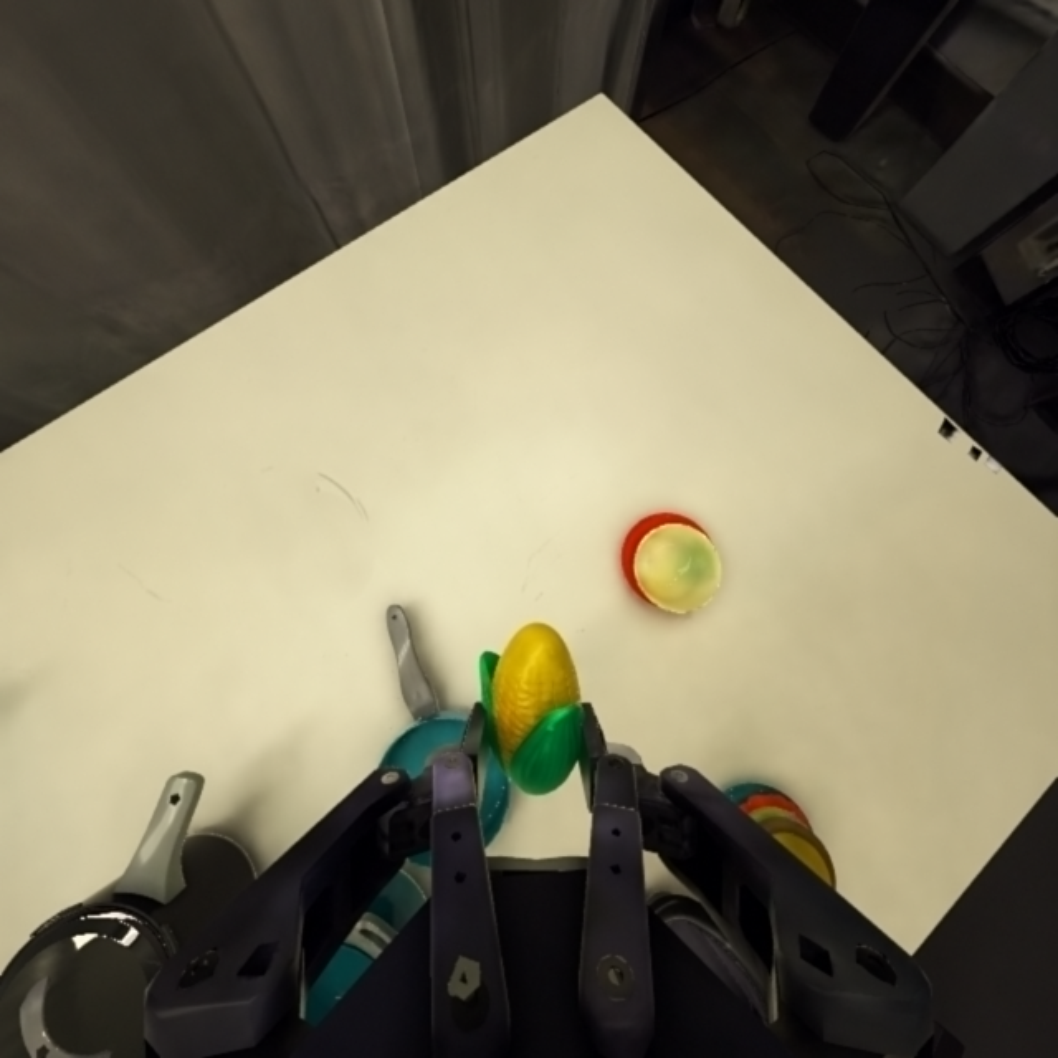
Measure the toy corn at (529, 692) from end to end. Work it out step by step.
True size: about 6.6 cm
Opposite edges: (517, 630), (550, 793)
Size in pixels = sqrt((550 - 517)^2 + (793 - 630)^2) = 166 px
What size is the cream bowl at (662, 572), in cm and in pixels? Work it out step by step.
True size: about 8.4 cm
Opposite edges: (677, 524), (677, 613)
Size in pixels = 613 - 524 = 89 px
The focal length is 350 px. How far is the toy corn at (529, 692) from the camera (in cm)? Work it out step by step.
Depth = focal length * true size / size in pixels = 350 * 6.6 / 166 = 13.9 cm
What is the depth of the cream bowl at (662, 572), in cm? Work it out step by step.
Depth = focal length * true size / size in pixels = 350 * 8.4 / 89 = 33.0 cm
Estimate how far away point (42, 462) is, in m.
0.368
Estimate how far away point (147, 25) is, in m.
0.357
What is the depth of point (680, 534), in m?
0.348
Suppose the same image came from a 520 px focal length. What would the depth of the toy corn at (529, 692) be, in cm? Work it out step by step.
Depth = focal length * true size / size in pixels = 520 * 6.6 / 166 = 20.7 cm
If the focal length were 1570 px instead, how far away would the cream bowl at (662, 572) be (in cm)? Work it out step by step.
Depth = focal length * true size / size in pixels = 1570 * 8.4 / 89 = 148.2 cm
